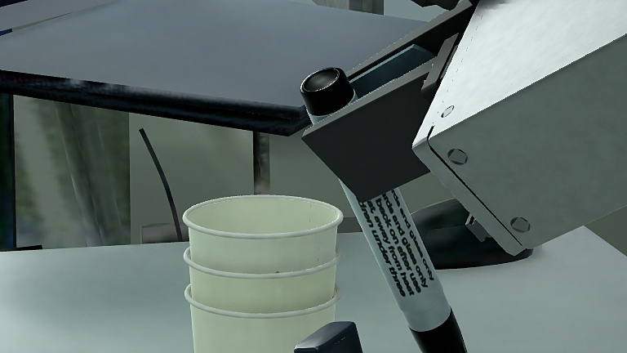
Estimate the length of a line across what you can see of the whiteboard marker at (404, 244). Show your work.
Real size ≈ 1.6 cm
Edge pixels: (375, 258), (420, 237)
Apparent size = √((420 - 375)² + (258 - 237)²) = 50 px
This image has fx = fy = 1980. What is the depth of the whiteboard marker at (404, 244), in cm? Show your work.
Depth = focal length · real size / apparent size = 1980 · 1.6 / 50 = 63.4 cm
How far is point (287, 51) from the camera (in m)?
1.410
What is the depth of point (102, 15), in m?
1.531
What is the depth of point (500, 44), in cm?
54.1
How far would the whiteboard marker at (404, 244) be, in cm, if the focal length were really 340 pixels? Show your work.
Depth = focal length · real size / apparent size = 340 · 1.6 / 50 = 10.9 cm
